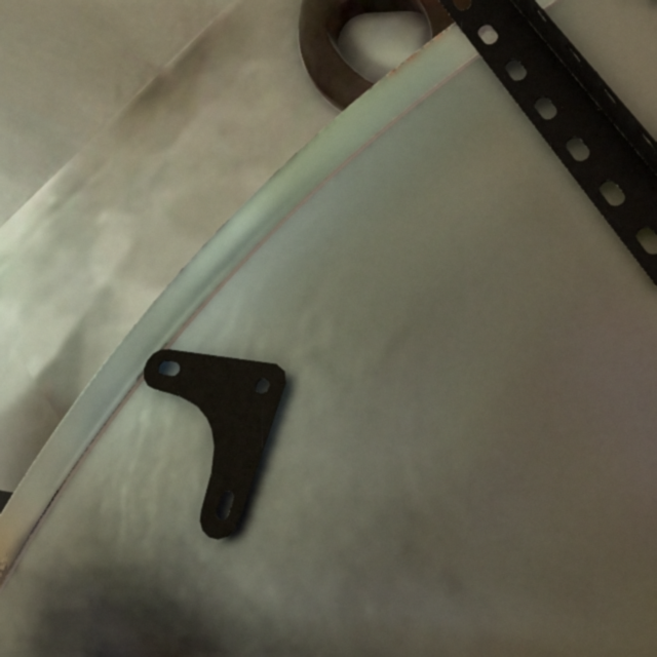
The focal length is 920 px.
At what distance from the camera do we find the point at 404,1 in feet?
4.481

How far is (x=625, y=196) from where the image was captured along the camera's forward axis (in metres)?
0.337

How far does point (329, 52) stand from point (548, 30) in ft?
3.468

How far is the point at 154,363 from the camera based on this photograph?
1.342ft

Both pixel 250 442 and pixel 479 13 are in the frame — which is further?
pixel 479 13

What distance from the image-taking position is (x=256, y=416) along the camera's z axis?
14.76 inches

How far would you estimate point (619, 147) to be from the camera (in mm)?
345

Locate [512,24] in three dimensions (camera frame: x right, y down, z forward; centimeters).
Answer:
(7.8, -12.8, 38.8)

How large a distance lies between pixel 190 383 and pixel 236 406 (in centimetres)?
2.8

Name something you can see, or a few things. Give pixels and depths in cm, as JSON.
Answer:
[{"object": "black corner bracket", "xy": [248, 428], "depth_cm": 37.4}]

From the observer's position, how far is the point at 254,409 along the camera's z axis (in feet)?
1.236

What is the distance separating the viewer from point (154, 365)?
0.409 metres

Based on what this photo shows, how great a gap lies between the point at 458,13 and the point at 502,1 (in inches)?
0.78

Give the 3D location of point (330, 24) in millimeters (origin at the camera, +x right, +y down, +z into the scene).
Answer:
(2, -467, 1407)

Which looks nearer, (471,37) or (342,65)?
(471,37)

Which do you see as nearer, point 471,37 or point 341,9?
point 471,37

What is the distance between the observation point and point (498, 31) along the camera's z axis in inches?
15.33
